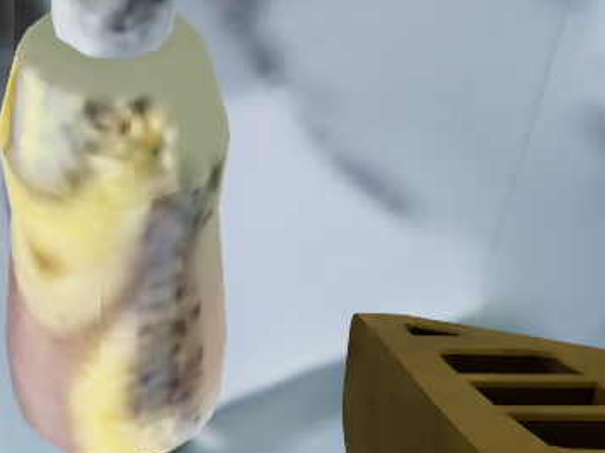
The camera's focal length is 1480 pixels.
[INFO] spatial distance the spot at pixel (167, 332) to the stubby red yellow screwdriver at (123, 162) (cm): 2.8
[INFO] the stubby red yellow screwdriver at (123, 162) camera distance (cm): 16.4
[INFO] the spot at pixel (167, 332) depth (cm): 18.2
